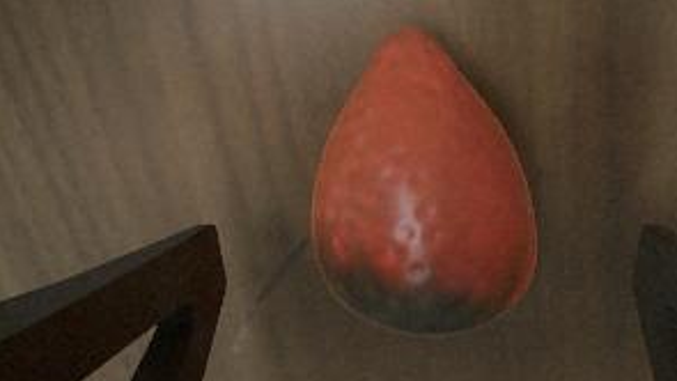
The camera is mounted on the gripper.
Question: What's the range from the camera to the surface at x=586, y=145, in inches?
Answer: approximately 4.6 in

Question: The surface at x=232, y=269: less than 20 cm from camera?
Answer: yes

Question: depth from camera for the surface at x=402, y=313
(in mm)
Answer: approximately 93 mm

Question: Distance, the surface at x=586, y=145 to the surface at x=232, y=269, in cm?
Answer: approximately 8.1 cm

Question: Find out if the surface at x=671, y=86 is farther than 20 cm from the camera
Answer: no

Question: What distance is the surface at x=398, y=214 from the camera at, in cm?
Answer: approximately 8.9 cm

